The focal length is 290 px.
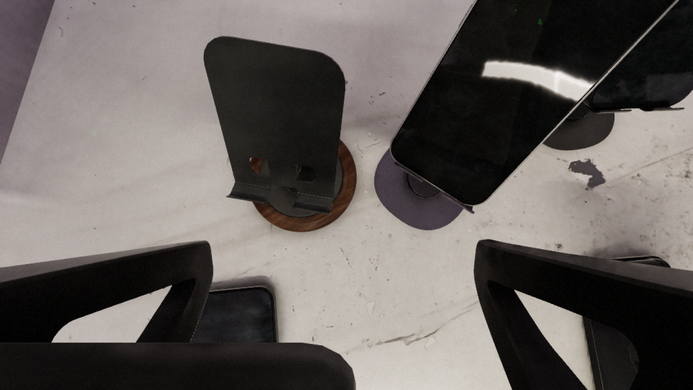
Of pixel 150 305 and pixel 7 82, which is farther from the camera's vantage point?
pixel 7 82

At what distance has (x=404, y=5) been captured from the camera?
0.937 feet

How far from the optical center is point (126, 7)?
0.937 ft

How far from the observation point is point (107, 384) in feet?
0.074

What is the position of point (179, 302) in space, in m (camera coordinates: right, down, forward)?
(-0.051, 0.033, 0.089)

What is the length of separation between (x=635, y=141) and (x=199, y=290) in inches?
14.23

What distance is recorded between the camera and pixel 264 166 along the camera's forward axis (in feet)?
0.824

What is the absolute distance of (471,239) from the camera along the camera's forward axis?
25.2 cm

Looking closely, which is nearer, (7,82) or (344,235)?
(344,235)

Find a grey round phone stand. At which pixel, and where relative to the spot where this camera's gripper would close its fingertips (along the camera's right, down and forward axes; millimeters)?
(409,204), offset (56, -13, 149)

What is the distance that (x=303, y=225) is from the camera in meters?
0.246

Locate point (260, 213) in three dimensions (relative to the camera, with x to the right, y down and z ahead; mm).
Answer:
(-74, 16, 251)

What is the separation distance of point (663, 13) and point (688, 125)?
0.764ft

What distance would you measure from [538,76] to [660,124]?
0.741 feet

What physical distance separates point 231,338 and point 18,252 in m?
0.201

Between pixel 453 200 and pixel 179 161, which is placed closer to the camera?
pixel 453 200

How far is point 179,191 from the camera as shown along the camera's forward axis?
0.848ft

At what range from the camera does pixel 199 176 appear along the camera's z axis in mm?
260
